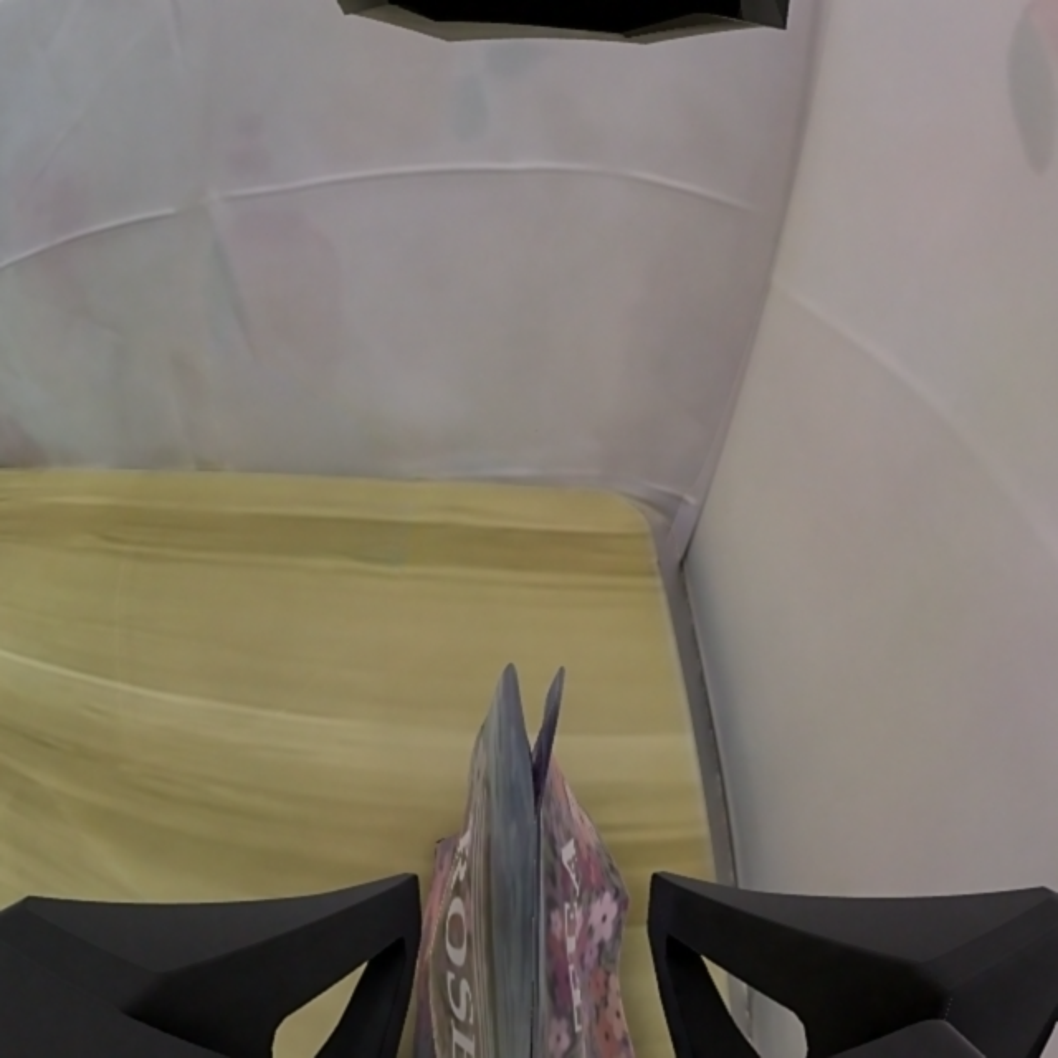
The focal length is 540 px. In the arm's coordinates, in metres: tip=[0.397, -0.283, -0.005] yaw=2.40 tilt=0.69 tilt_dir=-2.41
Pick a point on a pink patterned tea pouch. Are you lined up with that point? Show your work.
Pink patterned tea pouch: at (544, 868)
Spot straight below the gripper: (516, 927)
Gap right in the image: about 0.003 m
Gap up in the image: about 0.009 m
Image right, in the arm's axes = (cos(yaw), sin(yaw)) = (cos(2.40), sin(2.40)) = (-0.737, 0.675)
Image up, in the arm's axes = (-sin(yaw), cos(yaw)) = (-0.675, -0.737)
Move = gap right * image right + gap up * image up = 0.003 * (-0.737, 0.675) + 0.009 * (-0.675, -0.737) = (-0.008, -0.005) m
Target = tip + move = (0.397, -0.283) + (-0.008, -0.005) = (0.389, -0.288) m
Distance to move = sqrt((-0.008)^2 + (-0.005)^2) = 0.009 m
Lined up (within 0.02 m)? 0.009 < 0.02, so yes
